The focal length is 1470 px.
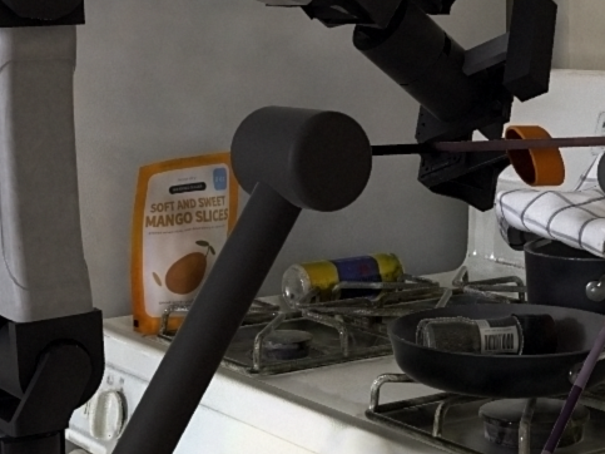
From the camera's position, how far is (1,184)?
3.235 ft

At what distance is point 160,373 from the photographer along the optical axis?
689 millimetres

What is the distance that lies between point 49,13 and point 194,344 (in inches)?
13.72

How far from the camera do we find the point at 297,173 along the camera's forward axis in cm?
68.1

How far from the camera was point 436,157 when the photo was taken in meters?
1.215

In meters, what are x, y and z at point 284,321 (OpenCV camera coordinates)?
(-0.020, 0.109, 1.703)

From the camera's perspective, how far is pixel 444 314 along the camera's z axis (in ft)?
4.399

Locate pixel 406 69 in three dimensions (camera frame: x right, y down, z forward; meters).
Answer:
(0.081, -0.123, 1.149)

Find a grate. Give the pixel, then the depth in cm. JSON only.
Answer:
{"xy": [259, 315], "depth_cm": 156.0}

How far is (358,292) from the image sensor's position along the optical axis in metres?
1.761

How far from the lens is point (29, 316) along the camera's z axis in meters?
0.987

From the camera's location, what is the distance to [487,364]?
1160mm
